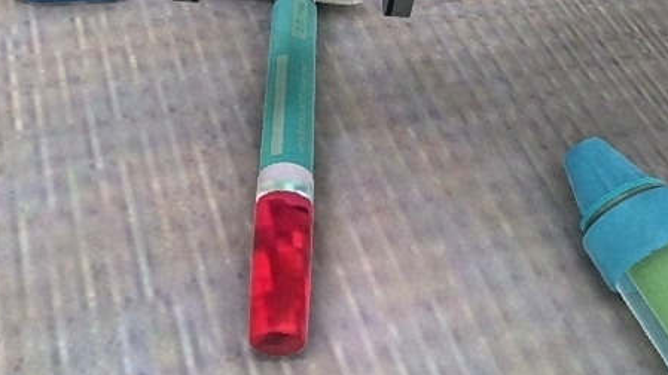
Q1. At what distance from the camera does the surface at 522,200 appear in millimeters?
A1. 236

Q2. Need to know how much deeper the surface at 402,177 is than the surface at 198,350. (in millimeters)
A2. 44

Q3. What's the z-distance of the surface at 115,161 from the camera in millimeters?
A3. 229

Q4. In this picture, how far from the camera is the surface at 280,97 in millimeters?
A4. 231

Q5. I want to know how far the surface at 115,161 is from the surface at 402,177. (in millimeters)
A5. 95

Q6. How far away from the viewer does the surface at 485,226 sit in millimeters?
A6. 227

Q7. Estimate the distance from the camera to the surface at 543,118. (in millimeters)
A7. 260

